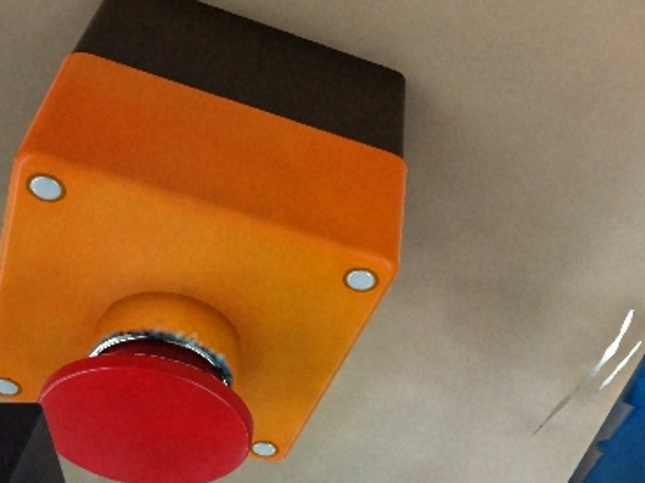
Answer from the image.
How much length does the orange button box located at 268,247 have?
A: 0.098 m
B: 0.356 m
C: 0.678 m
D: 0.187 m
A
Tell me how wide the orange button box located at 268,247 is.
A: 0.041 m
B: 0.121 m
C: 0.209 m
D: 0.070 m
D
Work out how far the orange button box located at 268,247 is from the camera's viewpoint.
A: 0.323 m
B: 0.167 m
B
